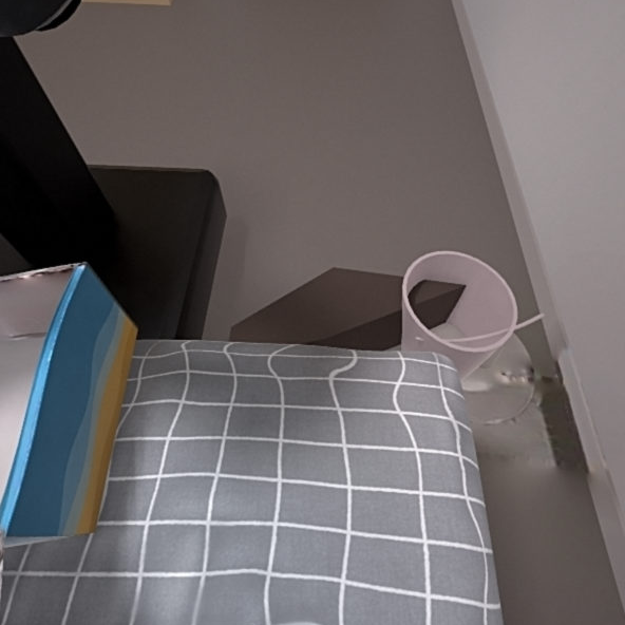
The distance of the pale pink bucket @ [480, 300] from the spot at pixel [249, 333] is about 53.4 centimeters.
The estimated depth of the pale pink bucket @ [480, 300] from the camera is 95.9 centimeters.
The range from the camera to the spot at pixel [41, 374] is 33.7 centimeters.
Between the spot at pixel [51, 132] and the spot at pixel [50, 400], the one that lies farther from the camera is the spot at pixel [51, 132].
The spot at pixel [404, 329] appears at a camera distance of 94.5 centimeters.
